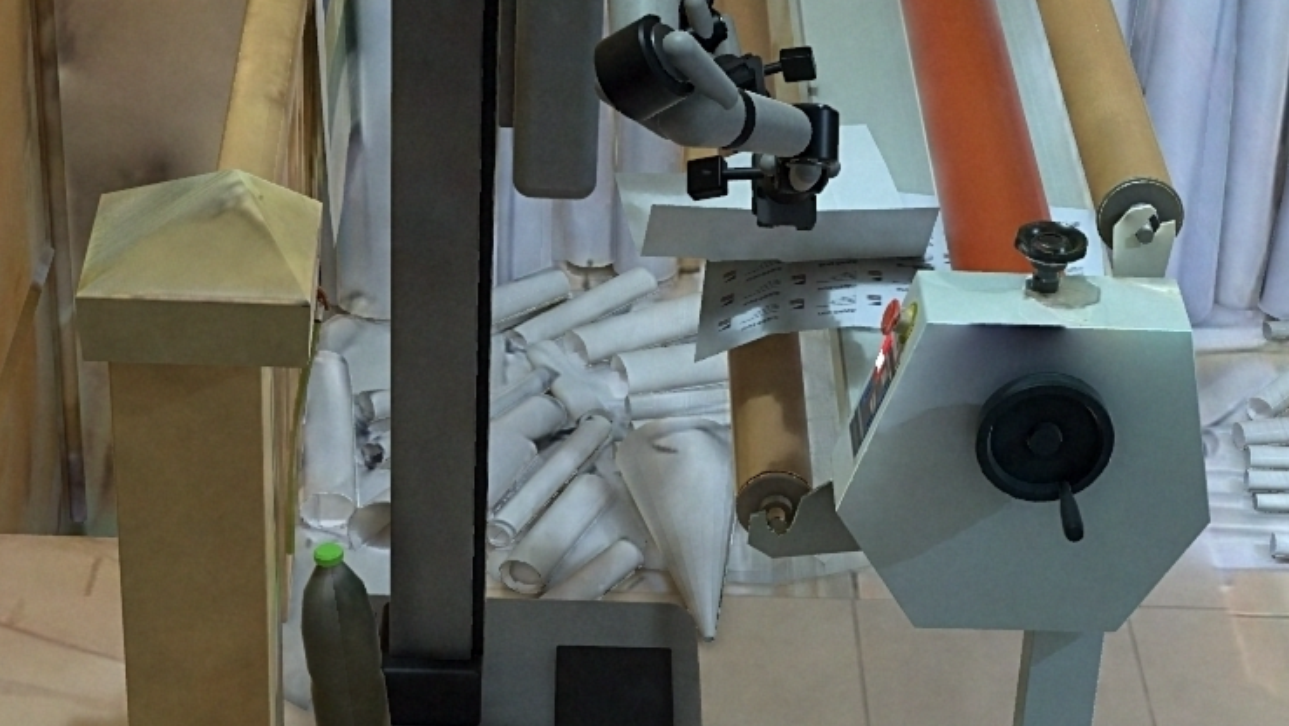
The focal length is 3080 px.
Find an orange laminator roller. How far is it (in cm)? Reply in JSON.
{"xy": [965, 107], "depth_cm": 368.9}
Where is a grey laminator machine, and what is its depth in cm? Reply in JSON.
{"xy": [921, 465], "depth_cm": 320.9}
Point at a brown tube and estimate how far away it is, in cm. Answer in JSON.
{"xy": [1136, 159], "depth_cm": 326.0}
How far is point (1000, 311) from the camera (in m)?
3.149
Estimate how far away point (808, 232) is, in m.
3.516
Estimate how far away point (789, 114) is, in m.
3.157
